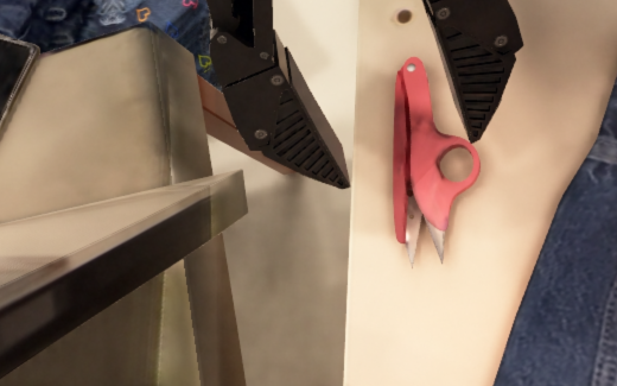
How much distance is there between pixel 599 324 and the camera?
29.4 cm

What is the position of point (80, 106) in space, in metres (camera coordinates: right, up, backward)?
(-0.259, 0.099, -0.736)

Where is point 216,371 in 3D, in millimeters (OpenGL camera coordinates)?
(-92, -178, -645)

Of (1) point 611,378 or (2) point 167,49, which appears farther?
(2) point 167,49

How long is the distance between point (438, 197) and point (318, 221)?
0.829 m

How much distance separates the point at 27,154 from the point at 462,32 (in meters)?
0.635

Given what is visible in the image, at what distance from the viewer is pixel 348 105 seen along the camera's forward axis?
1.178 meters

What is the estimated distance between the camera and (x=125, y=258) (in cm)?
41.8

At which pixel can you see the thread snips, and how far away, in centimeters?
[421,170], 33.4 centimeters

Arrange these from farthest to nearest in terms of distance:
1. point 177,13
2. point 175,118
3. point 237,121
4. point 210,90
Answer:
1. point 177,13
2. point 210,90
3. point 175,118
4. point 237,121

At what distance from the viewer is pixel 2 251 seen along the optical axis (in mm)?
462

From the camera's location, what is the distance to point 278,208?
1.186 metres

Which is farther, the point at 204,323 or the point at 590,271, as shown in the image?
the point at 204,323

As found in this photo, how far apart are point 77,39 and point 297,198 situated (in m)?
0.456

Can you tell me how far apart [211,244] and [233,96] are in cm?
48.8

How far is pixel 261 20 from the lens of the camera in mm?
220

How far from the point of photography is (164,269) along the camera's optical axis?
1.513 ft

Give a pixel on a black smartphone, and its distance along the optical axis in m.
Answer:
[8, 57], 0.775 m

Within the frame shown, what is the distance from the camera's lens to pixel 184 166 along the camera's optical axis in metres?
0.708
